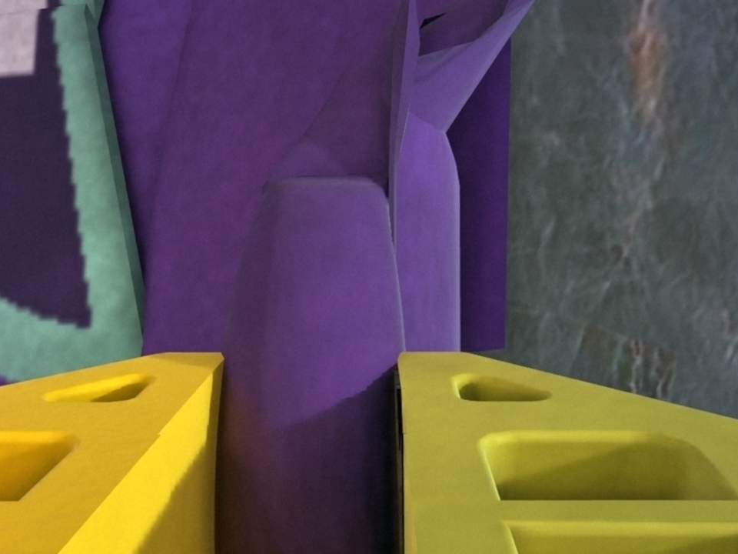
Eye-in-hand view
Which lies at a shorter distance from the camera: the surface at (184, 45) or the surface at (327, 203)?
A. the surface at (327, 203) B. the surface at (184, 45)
A
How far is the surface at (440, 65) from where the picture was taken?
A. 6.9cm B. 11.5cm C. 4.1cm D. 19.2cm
B
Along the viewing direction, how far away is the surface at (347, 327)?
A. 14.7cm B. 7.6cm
B
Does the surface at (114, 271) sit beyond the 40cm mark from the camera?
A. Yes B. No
B
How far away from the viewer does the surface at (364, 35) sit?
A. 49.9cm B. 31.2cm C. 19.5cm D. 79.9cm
C
